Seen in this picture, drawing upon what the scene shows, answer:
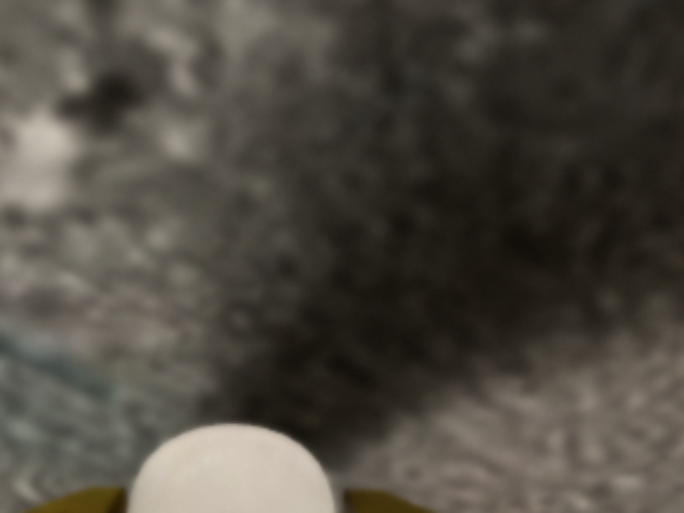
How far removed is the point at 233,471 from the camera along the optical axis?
77mm

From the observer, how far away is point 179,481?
0.251 feet

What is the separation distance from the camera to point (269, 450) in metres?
0.082

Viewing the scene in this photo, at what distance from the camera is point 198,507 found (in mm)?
72

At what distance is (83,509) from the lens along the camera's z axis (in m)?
0.073

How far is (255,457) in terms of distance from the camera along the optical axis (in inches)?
3.15

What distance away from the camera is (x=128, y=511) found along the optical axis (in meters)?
0.081

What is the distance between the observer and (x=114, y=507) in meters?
0.076
